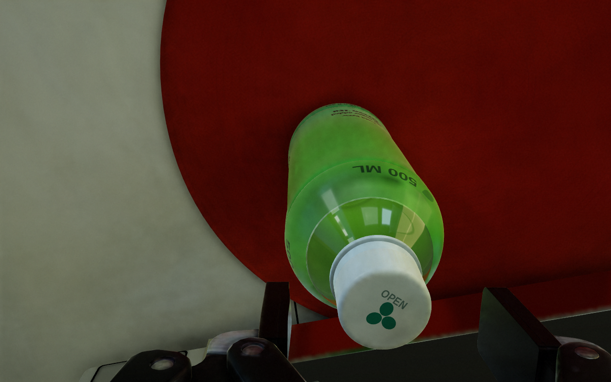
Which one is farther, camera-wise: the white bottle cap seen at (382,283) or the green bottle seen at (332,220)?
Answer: It's the green bottle.
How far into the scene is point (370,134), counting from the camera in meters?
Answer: Depth: 0.266 meters.
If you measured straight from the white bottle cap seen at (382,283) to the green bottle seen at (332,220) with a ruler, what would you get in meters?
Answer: 0.039 meters
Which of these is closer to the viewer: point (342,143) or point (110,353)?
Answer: Pretty sure it's point (342,143).
